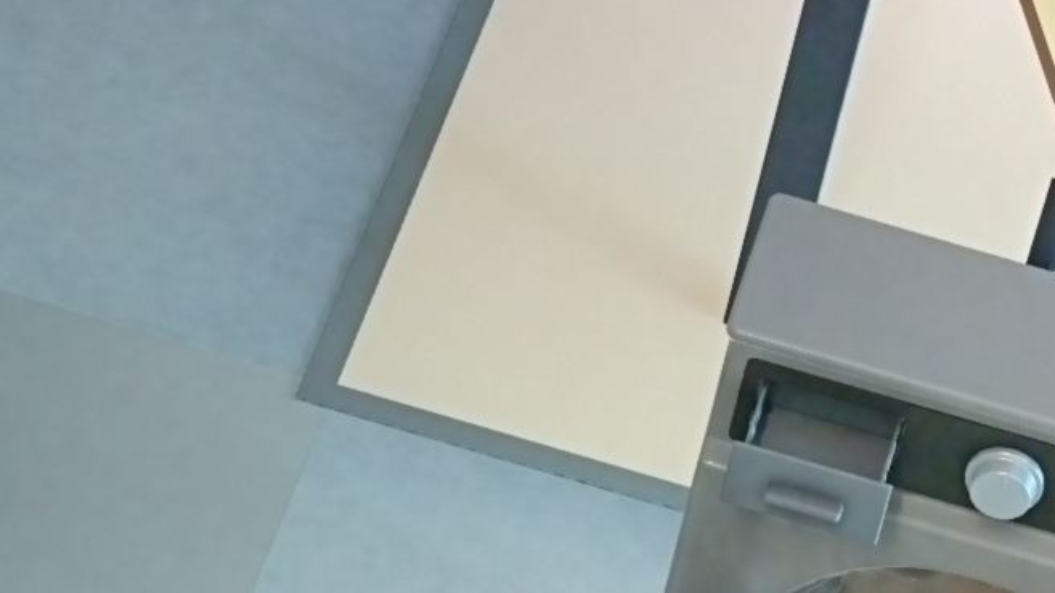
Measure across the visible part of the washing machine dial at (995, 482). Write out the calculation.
Real size ≈ 5.0 cm
Endpoints: (965, 482), (1043, 482)
Size in pixels = 1043 − 965 = 78 px
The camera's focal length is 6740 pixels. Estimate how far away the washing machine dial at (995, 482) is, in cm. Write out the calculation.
Depth = focal length × real size ÷ size in pixels = 6740 × 5.0 ÷ 78 = 432.1 cm
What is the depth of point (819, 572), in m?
4.30
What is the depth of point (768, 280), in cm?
424.3
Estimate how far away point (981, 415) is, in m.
4.21
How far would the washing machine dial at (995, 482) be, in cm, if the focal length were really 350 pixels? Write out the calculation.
Depth = focal length × real size ÷ size in pixels = 350 × 5.0 ÷ 78 = 22.4 cm
